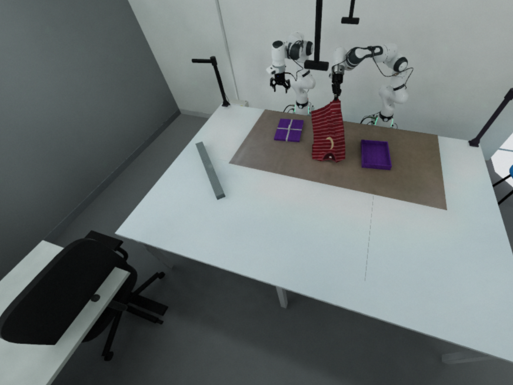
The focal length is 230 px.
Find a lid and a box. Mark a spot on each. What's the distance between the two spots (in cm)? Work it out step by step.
Lid: at (285, 126), depth ≈ 213.7 cm
Box: at (379, 153), depth ≈ 188.6 cm
Gap across the image ≈ 81.3 cm
Depth gap = 213.7 − 188.6 = 25.1 cm
Distance = √(gap across the image² + depth gap²) = √(81.3² + 25.1²) = 85.1 cm
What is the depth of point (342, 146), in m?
1.767
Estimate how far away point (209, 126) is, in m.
2.212
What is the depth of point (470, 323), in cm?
111.5
